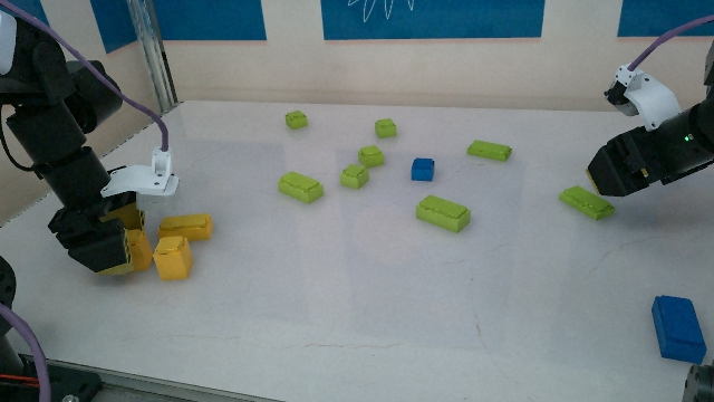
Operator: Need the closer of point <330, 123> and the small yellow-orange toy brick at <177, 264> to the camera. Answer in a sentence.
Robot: That would be the small yellow-orange toy brick at <177, 264>.
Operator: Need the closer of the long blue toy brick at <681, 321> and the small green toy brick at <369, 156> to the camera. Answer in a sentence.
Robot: That would be the long blue toy brick.
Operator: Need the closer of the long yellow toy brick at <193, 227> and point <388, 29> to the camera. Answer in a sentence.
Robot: That would be the long yellow toy brick at <193, 227>.
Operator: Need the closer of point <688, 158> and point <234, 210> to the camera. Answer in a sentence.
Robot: That would be point <688, 158>.
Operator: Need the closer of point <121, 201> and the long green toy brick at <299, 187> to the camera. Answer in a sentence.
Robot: That would be point <121, 201>.
